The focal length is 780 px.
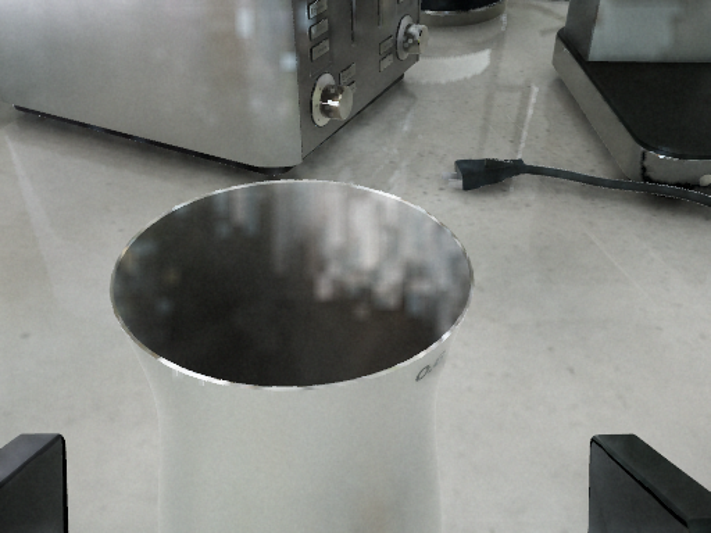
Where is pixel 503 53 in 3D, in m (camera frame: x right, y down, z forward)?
(0.145, -0.210, 0.770)

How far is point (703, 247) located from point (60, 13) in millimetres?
450

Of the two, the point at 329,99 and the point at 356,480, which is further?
the point at 329,99

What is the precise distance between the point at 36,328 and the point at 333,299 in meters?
0.24

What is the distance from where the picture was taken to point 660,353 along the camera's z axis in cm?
40.2

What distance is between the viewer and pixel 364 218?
0.21m

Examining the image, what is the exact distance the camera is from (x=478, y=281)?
1.481 ft

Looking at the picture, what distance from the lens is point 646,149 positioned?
1.697 ft

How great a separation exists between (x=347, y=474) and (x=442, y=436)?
189mm

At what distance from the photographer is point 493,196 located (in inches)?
21.01

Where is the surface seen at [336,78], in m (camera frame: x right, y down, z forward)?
(-0.013, -0.134, 0.556)

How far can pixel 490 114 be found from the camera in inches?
25.48

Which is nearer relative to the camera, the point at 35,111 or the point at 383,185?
the point at 383,185

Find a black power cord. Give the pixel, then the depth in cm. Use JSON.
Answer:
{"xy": [475, 179], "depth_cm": 53.3}

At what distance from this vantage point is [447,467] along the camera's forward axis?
0.34m

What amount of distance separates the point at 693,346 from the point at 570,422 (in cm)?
9.5

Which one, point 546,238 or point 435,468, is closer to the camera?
point 435,468

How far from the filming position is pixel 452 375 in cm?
38.5

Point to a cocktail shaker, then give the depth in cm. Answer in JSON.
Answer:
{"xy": [288, 288], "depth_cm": 22.5}
